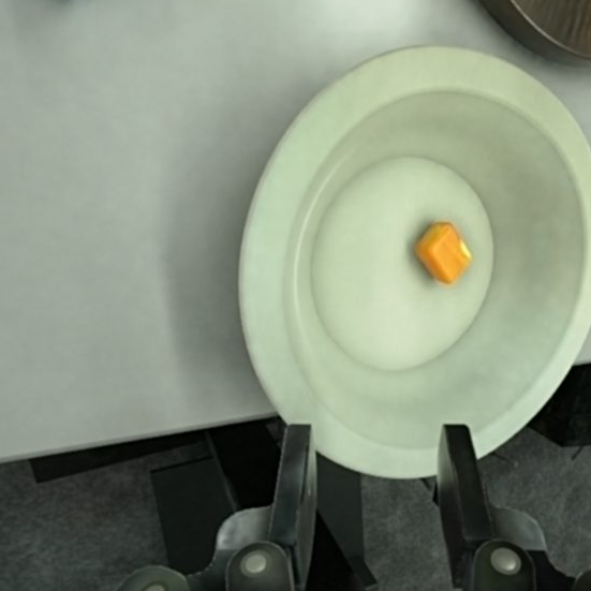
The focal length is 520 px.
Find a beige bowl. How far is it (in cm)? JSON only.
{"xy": [373, 189], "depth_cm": 20.5}
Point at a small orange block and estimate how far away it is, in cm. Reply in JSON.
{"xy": [449, 249], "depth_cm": 21.3}
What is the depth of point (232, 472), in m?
0.714
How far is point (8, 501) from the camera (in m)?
0.877
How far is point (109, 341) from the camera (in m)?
0.183
